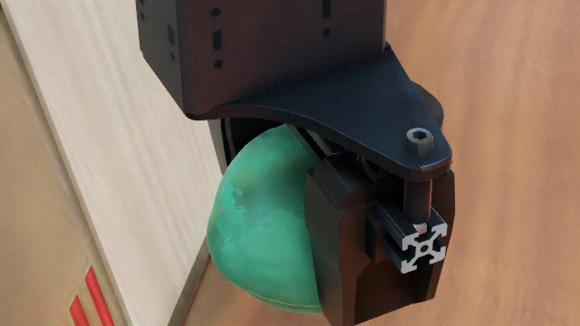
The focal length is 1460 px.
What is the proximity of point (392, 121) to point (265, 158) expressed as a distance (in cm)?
5.3

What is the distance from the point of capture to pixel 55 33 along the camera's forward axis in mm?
353

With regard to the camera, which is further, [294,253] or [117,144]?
[117,144]

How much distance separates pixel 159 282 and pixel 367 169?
126mm

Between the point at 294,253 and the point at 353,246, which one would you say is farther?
the point at 294,253

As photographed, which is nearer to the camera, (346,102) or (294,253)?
(346,102)

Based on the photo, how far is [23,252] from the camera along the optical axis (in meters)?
0.34

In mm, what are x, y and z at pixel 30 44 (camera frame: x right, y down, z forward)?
(-61, -28, 341)

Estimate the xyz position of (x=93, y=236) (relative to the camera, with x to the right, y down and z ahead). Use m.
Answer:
(-0.050, 0.019, 0.370)

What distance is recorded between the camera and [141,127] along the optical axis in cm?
39.7

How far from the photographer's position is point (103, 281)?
0.38 m

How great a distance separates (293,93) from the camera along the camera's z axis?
11.58 inches

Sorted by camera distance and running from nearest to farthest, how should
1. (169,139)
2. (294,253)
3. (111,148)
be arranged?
1. (294,253)
2. (111,148)
3. (169,139)

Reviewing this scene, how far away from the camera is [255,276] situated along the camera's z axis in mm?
332

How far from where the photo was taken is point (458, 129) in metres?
0.46

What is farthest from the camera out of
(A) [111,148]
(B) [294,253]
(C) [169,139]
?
(C) [169,139]

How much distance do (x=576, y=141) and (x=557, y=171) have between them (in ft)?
0.05

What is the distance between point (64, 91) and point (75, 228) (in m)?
0.03

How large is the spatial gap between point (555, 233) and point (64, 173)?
145 millimetres

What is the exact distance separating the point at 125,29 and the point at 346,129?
0.402 feet

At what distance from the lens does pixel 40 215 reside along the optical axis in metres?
0.35

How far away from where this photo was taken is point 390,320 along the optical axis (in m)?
0.40

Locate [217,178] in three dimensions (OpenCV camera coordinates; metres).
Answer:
(-0.022, 0.005, 0.447)
